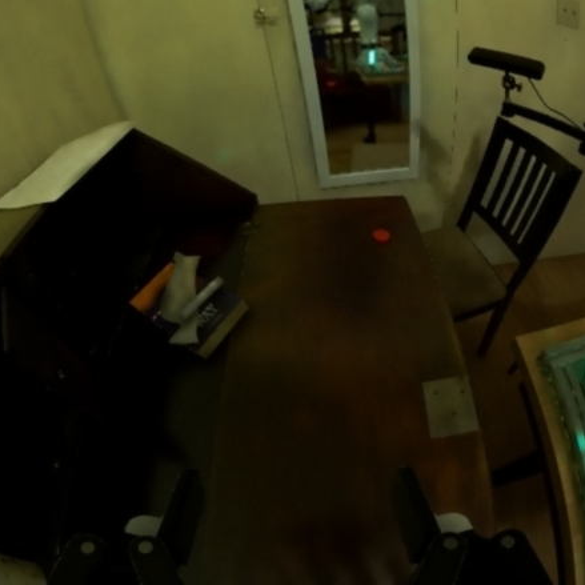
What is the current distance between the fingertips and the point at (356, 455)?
about 25.0 cm
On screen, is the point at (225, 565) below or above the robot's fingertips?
below
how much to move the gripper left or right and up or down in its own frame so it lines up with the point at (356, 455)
right 7.3 cm, down 16.2 cm
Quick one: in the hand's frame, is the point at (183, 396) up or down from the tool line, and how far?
down 13.8 cm
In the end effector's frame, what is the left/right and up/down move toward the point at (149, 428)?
left 19.6 cm, down 17.4 cm
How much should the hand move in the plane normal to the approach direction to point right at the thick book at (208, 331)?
left 12.1 cm, down 5.9 cm
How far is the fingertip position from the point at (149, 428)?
about 34.4 cm
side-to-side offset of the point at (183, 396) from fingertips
left 15.2 cm
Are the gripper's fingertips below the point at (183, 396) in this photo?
yes
